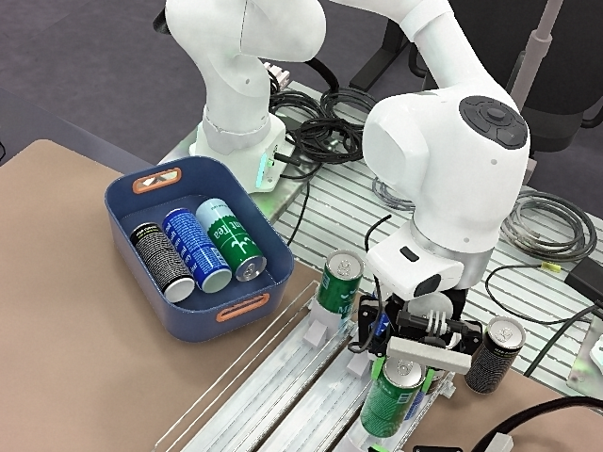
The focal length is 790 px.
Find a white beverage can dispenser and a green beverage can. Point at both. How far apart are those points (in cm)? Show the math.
White beverage can dispenser: pixel (294, 353), depth ≈ 110.4 cm
Green beverage can: pixel (336, 269), depth ≈ 104.6 cm
Difference in the image plane ≈ 13.3 cm
Depth difference = 110.4 − 104.6 = 5.8 cm
Distance = √(difference in the image plane² + depth difference²) = √(13.3² + 5.8²) = 14.5 cm
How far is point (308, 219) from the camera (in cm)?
148.6
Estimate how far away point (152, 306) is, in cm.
113.7
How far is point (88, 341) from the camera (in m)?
1.083
